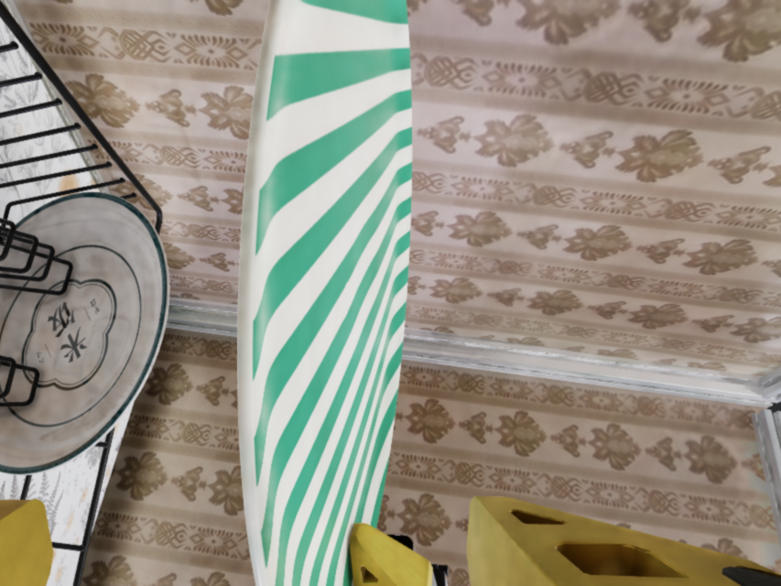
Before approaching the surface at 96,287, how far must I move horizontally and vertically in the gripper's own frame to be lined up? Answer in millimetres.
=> 151 mm to the left, 67 mm down
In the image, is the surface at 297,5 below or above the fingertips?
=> above
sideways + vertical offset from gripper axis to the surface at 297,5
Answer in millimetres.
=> 5 mm to the right, 82 mm up
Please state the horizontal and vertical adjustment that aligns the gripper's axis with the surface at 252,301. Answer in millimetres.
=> 1 mm to the left, 35 mm up
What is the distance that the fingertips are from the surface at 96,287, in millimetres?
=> 357 mm
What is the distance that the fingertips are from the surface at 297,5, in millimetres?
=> 95 mm
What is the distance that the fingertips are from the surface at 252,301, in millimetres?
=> 36 mm
